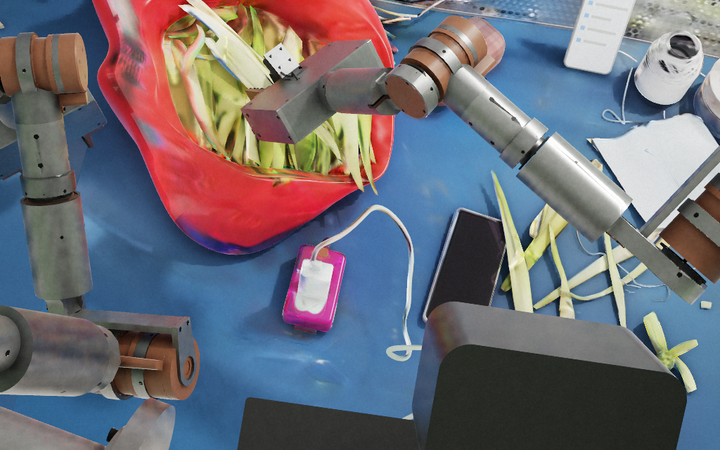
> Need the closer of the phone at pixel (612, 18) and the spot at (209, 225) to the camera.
The spot at (209, 225).
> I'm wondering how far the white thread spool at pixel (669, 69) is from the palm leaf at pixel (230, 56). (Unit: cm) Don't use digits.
Sixty centimetres.
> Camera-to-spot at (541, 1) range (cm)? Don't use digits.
One hundred forty-two centimetres.
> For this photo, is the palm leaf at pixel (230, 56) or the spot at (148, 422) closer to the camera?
The spot at (148, 422).
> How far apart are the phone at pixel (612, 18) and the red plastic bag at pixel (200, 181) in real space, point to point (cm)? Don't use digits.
Sixty-two centimetres.
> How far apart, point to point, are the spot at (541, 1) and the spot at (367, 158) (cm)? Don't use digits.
Thirty-eight centimetres.
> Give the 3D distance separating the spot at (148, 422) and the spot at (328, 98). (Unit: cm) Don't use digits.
Fifty centimetres.
